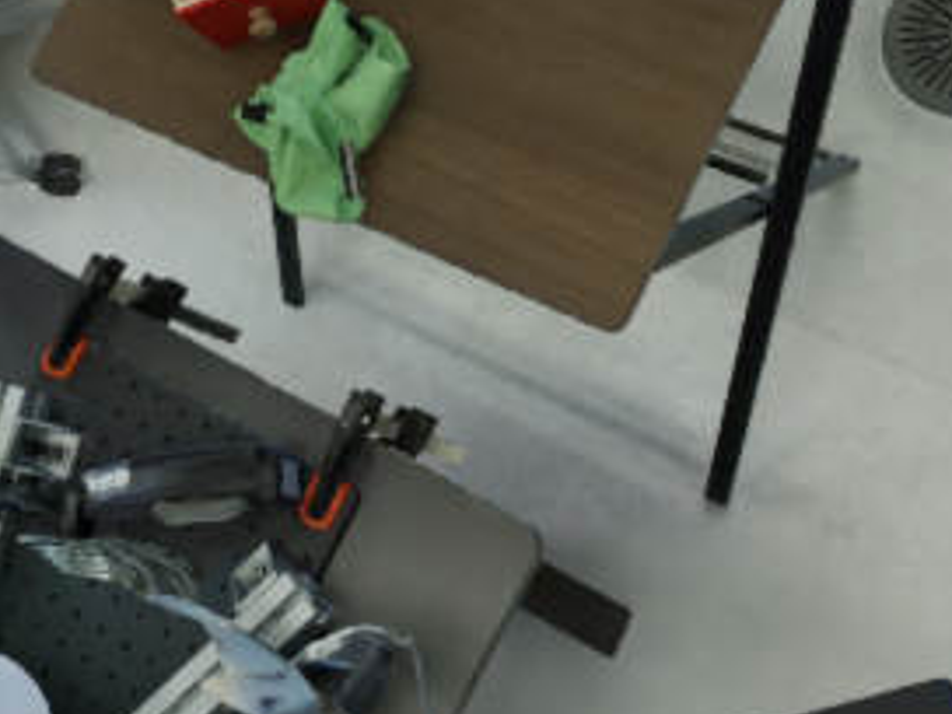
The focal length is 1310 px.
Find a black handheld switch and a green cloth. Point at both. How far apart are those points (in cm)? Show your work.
Black handheld switch: at (232, 495), depth ~ 95.7 cm
Green cloth: at (309, 141), depth ~ 107.3 cm
Offset across the image ~ 27.3 cm
Depth offset = 107.3 - 95.7 = 11.6 cm
Distance = sqrt(offset across the image**2 + depth offset**2) = sqrt(27.3**2 + 11.6**2) = 29.7 cm
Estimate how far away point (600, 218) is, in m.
1.037
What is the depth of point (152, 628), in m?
1.000
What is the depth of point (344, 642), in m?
0.871
